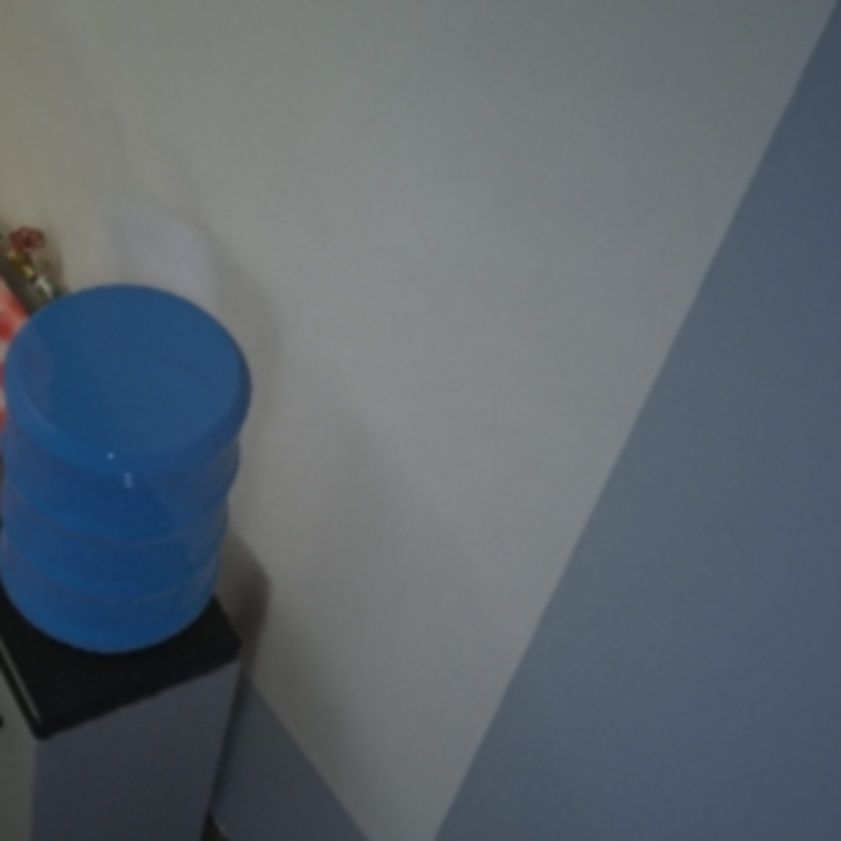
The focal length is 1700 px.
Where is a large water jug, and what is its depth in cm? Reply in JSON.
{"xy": [126, 529], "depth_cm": 184.1}
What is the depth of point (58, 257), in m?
2.521
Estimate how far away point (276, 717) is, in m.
2.528
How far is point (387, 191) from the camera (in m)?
1.743
